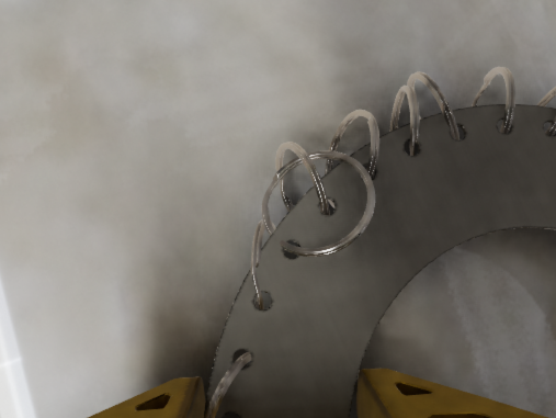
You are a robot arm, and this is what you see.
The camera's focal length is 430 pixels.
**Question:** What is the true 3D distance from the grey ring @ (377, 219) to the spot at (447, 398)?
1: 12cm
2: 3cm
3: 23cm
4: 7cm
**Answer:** 2: 3cm

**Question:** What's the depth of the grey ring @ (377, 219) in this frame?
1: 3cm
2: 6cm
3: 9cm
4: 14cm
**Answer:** 3: 9cm

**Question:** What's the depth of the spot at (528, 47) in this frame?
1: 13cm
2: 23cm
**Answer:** 1: 13cm

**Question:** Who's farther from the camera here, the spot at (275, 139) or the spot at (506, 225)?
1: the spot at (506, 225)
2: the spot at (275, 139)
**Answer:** 2: the spot at (275, 139)

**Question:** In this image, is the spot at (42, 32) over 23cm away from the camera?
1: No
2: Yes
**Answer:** 1: No

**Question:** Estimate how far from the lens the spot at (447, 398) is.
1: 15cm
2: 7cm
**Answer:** 2: 7cm

